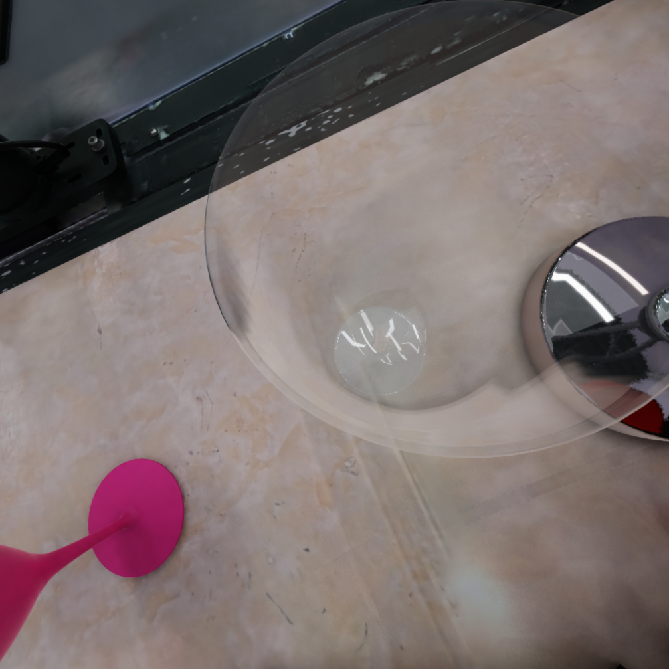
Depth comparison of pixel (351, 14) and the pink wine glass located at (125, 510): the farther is pixel (351, 14).
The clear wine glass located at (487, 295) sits 8.4 cm from the camera.
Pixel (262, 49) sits 26.3 cm from the camera.
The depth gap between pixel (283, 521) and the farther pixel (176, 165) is 8.3 cm.
